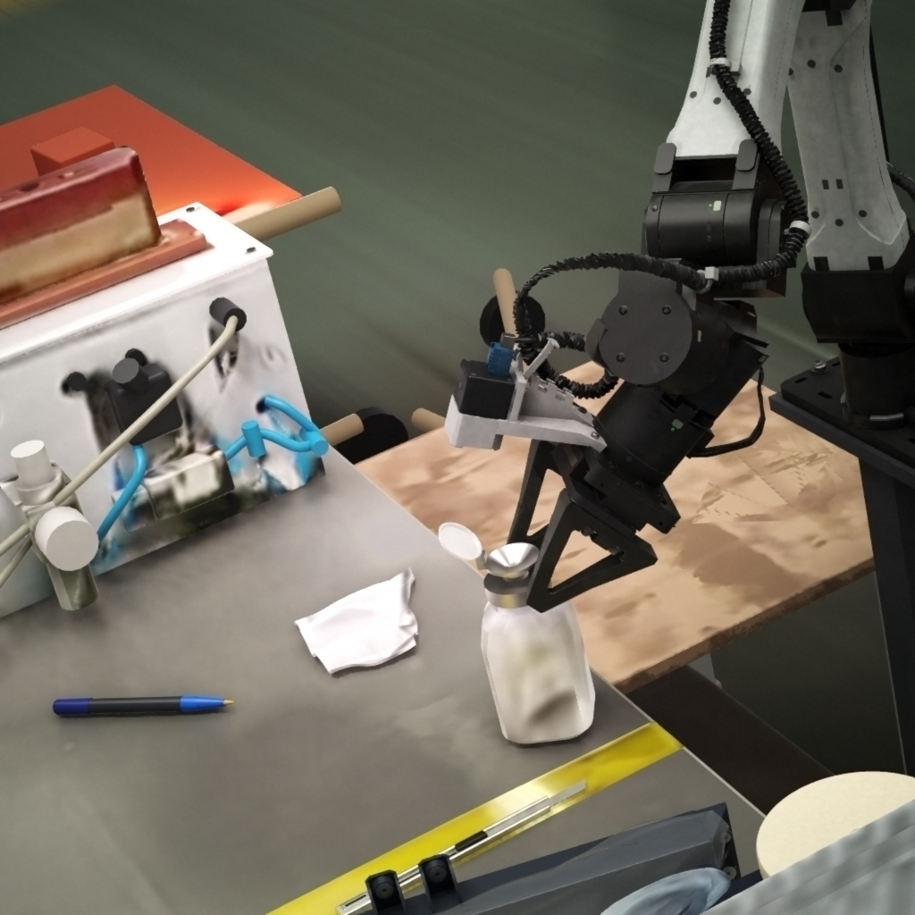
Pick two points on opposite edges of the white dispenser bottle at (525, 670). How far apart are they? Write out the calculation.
Real size ≈ 6.5 cm
Edge pixels: (488, 679), (586, 657)
Apparent size = √((586 - 488)² + (679 - 657)²) = 100 px
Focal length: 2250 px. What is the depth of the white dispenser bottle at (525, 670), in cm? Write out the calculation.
Depth = focal length × real size / apparent size = 2250 × 6.5 / 100 = 146.2 cm
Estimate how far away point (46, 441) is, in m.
1.674
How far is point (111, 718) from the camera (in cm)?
154.7
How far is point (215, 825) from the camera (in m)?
1.410
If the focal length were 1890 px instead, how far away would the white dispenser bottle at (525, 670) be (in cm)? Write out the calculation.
Depth = focal length × real size / apparent size = 1890 × 6.5 / 100 = 122.8 cm
